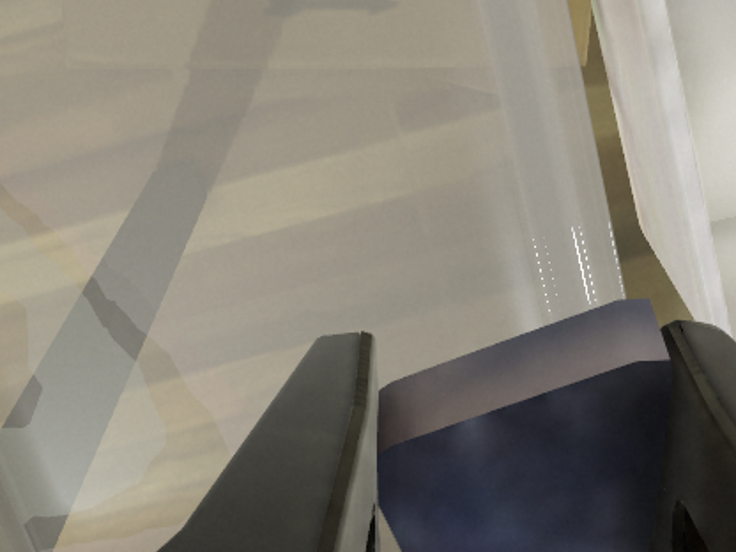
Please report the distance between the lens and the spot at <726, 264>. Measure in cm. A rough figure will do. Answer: 20
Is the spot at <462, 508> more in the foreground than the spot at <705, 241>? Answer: yes
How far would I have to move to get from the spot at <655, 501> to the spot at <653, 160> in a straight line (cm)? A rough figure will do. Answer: 9
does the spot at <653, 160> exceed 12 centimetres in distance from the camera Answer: yes
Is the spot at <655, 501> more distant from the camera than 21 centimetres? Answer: no
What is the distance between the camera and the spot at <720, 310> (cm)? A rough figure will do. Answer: 17
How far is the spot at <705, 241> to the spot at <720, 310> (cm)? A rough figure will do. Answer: 1
